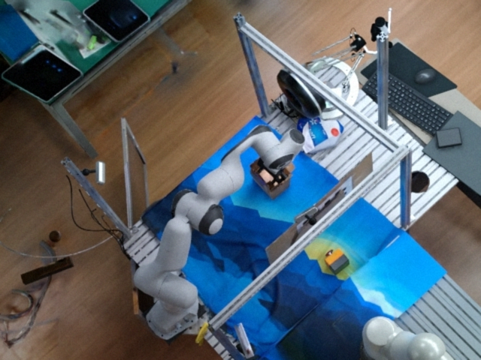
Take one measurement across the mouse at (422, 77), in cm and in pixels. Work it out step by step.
Real span ≈ 9.5 cm
Edges: (414, 81), (435, 71)
Span in pixels = √((435 − 414)² + (81 − 71)²) = 23 px
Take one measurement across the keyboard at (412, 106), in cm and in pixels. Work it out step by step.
Real span ≈ 12.8 cm
Edges: (405, 118), (421, 93)
Span in pixels = √((421 − 405)² + (118 − 93)²) = 30 px
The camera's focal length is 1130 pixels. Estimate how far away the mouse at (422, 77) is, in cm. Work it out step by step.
Depth = focal length × real span / span in pixels = 1130 × 9.5 / 23 = 466.7 cm
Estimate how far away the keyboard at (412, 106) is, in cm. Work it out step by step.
Depth = focal length × real span / span in pixels = 1130 × 12.8 / 30 = 482.1 cm
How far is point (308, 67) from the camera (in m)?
4.773
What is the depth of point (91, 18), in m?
5.069
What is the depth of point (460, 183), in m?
4.704
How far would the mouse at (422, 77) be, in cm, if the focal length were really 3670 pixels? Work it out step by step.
Depth = focal length × real span / span in pixels = 3670 × 9.5 / 23 = 1515.9 cm
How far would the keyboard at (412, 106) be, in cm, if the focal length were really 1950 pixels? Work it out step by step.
Depth = focal length × real span / span in pixels = 1950 × 12.8 / 30 = 832.0 cm
